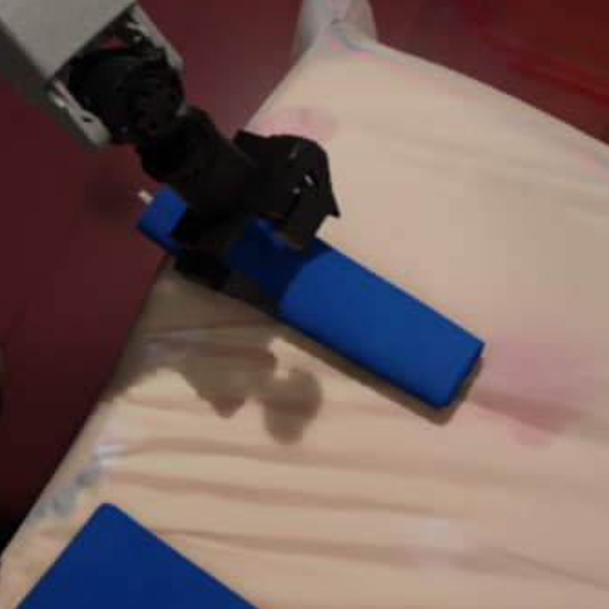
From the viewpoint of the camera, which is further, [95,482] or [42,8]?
[95,482]

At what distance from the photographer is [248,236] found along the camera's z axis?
4.696 feet

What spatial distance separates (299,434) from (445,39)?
0.772 m

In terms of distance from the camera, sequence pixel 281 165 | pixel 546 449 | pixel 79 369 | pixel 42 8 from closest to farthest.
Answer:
1. pixel 42 8
2. pixel 281 165
3. pixel 546 449
4. pixel 79 369

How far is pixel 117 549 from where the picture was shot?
1403mm

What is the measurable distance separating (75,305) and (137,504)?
60.5cm

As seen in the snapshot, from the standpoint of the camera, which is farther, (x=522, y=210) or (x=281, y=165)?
(x=522, y=210)

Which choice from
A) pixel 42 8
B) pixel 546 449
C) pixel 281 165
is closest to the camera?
pixel 42 8

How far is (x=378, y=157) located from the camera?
148.3cm

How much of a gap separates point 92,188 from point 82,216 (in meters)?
0.033

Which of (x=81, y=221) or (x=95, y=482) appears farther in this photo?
(x=81, y=221)

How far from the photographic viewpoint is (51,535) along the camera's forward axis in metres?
1.415

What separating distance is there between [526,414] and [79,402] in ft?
2.247

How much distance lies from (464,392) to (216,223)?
0.254 m

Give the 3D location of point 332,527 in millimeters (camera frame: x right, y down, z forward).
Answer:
(22, 178, 1409)

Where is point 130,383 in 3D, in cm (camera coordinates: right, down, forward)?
(-14.1, 6.4, 144.4)

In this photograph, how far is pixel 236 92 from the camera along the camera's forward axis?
6.708 feet

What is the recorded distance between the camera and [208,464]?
4.665ft

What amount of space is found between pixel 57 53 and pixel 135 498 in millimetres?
381

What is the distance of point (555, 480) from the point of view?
141.3 centimetres

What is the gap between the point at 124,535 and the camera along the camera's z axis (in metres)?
1.406

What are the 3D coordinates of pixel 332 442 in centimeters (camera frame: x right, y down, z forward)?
(2.3, 11.0, 142.4)

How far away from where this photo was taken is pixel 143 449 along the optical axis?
56.12 inches
